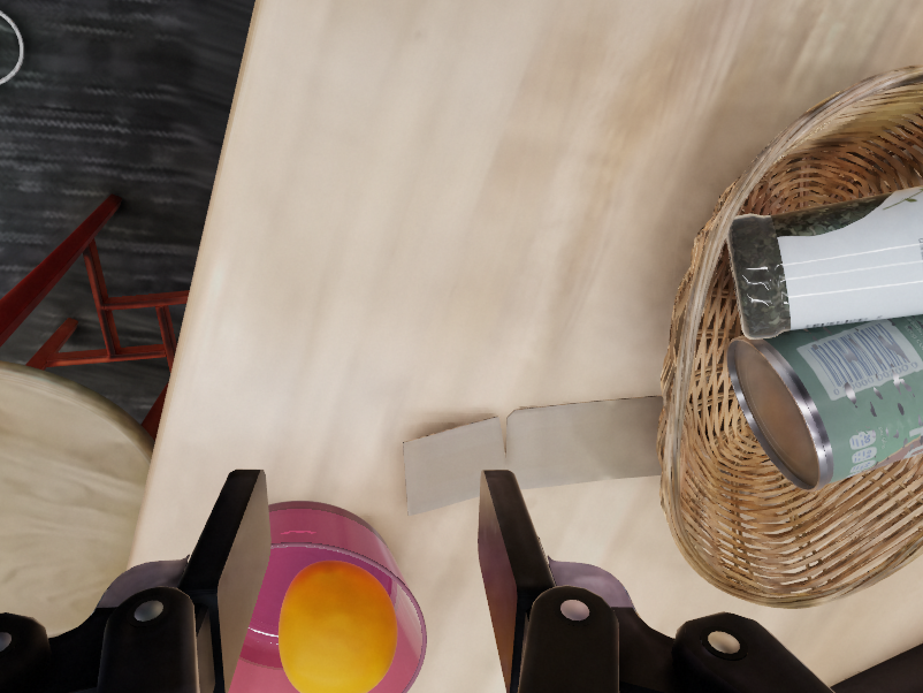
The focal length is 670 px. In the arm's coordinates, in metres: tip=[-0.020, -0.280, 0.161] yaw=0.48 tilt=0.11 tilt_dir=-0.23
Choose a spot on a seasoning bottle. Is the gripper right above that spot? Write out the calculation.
Seasoning bottle: pixel (782, 261)
Where the gripper would land: (354, 274)
Gap right in the image: about 0.152 m
Gap up in the image: about 0.019 m
Image right, in the arm's axes = (cos(yaw), sin(yaw)) = (cos(0.48), sin(0.48)) = (0.887, 0.462)
Image up, in the arm's axes = (-sin(yaw), cos(yaw)) = (-0.462, 0.887)
Move = gap right * image right + gap up * image up = 0.152 * (0.887, 0.462) + 0.019 * (-0.462, 0.887) = (0.126, 0.087) m
Target = tip + move = (-0.020, -0.280) + (0.126, 0.087) = (0.106, -0.193) m
Length of the move = sqrt(0.126^2 + 0.087^2) = 0.153 m
Lined up (within 0.02 m)? 0.153 >= 0.02, so no
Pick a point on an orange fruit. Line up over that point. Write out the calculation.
Orange fruit: pixel (360, 632)
Where the gripper would land: (354, 274)
Gap right in the image: about -0.001 m
Gap up in the image: about -0.152 m
Image right, in the arm's axes = (cos(yaw), sin(yaw)) = (cos(0.48), sin(0.48)) = (0.887, 0.462)
Image up, in the arm's axes = (-sin(yaw), cos(yaw)) = (-0.462, 0.887)
Move = gap right * image right + gap up * image up = -0.001 * (0.887, 0.462) + (-0.152) * (-0.462, 0.887) = (0.069, -0.135) m
Target = tip + move = (-0.020, -0.280) + (0.069, -0.135) = (0.049, -0.415) m
Length of the move = sqrt(0.069^2 + (-0.135)^2) = 0.152 m
Lined up before the move (within 0.02 m)? 0.152 >= 0.02, so no
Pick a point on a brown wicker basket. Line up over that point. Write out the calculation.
Brown wicker basket: pixel (684, 499)
Where the gripper would land: (354, 274)
Gap right in the image: about 0.147 m
Gap up in the image: about -0.100 m
Image right, in the arm's axes = (cos(yaw), sin(yaw)) = (cos(0.48), sin(0.48)) = (0.887, 0.462)
Image up, in the arm's axes = (-sin(yaw), cos(yaw)) = (-0.462, 0.887)
Move = gap right * image right + gap up * image up = 0.147 * (0.887, 0.462) + (-0.100) * (-0.462, 0.887) = (0.177, -0.021) m
Target = tip + move = (-0.020, -0.280) + (0.177, -0.021) = (0.157, -0.301) m
Length of the move = sqrt(0.177^2 + (-0.021)^2) = 0.178 m
Lined up before the move (within 0.02 m)? 0.178 >= 0.02, so no
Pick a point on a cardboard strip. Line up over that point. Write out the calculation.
Cardboard strip: pixel (562, 457)
Where the gripper would land: (354, 274)
Gap right in the image: about 0.100 m
Gap up in the image: about -0.096 m
Image right, in the arm's axes = (cos(yaw), sin(yaw)) = (cos(0.48), sin(0.48)) = (0.887, 0.462)
Image up, in the arm's axes = (-sin(yaw), cos(yaw)) = (-0.462, 0.887)
Move = gap right * image right + gap up * image up = 0.100 * (0.887, 0.462) + (-0.096) * (-0.462, 0.887) = (0.133, -0.039) m
Target = tip + move = (-0.020, -0.280) + (0.133, -0.039) = (0.113, -0.319) m
Length of the move = sqrt(0.133^2 + (-0.039)^2) = 0.139 m
Lined up before the move (within 0.02 m)? 0.139 >= 0.02, so no
